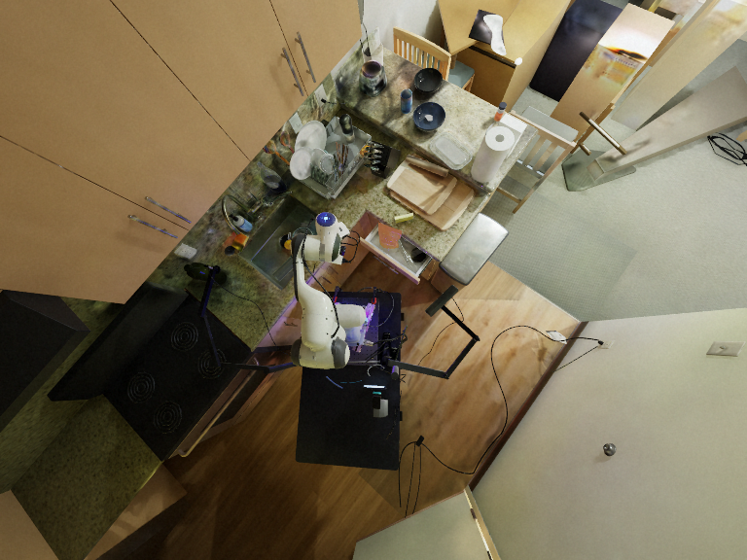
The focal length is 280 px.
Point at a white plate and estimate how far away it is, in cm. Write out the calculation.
Position in the image: (299, 171)
Endpoints: (302, 147), (302, 179)
Size in the image = 179 - 147 = 32 px
True size ≈ 19.4 cm
Distance = focal length * true size / size in the image = 280 * 19.4 / 32 = 169.8 cm
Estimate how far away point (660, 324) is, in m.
1.534
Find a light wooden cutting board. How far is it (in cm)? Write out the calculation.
Position in the image: (433, 192)
Endpoints: (397, 167), (446, 199)
Size in the image = sqrt((446 - 397)^2 + (199 - 167)^2) = 59 px
True size ≈ 36.7 cm
Distance = focal length * true size / size in the image = 280 * 36.7 / 59 = 174.2 cm
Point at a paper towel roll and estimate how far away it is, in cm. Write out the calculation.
Position in the image: (497, 147)
Endpoints: (478, 180), (504, 127)
Size in the image = sqrt((504 - 478)^2 + (180 - 127)^2) = 59 px
True size ≈ 29.0 cm
Distance = focal length * true size / size in the image = 280 * 29.0 / 59 = 137.6 cm
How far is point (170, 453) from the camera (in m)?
1.606
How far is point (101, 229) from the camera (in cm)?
91.4
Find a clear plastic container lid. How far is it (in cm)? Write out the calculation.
Position in the image: (447, 154)
Endpoints: (434, 137), (465, 164)
Size in the image = sqrt((465 - 434)^2 + (164 - 137)^2) = 41 px
True size ≈ 24.9 cm
Distance = focal length * true size / size in the image = 280 * 24.9 / 41 = 170.0 cm
